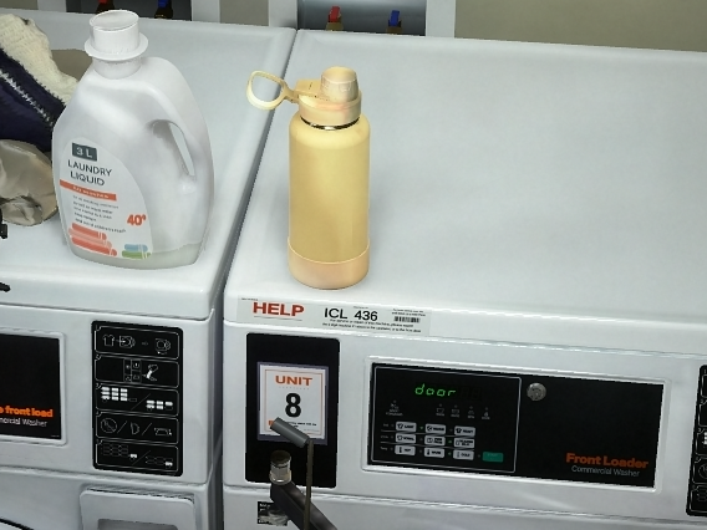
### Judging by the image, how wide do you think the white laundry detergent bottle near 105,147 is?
0.18 m

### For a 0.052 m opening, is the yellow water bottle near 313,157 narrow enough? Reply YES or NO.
NO

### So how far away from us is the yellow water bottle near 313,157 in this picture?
2.28 m

